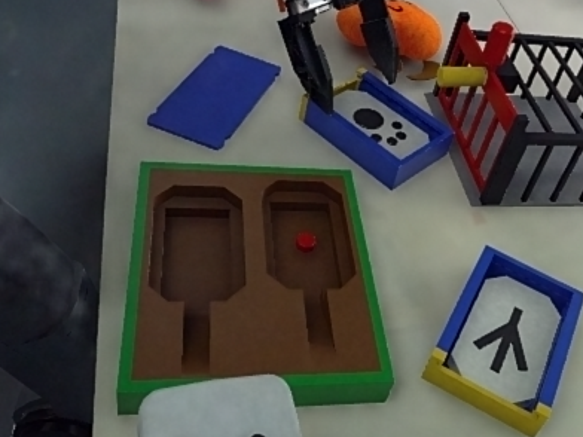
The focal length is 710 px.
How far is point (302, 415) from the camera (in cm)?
37.5
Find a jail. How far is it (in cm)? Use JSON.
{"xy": [497, 162], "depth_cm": 50.2}
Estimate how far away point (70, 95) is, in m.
1.730
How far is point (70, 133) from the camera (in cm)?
163.6
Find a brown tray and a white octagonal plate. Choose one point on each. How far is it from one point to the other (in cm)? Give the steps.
Brown tray: pixel (240, 256), depth ≈ 43.0 cm
White octagonal plate: pixel (519, 323), depth ≈ 43.6 cm
Offset across the image ≈ 17.6 cm
Depth offset = 43.6 − 43.0 = 0.6 cm
Distance = √(offset across the image² + depth offset²) = √(17.6² + 0.6²) = 17.6 cm
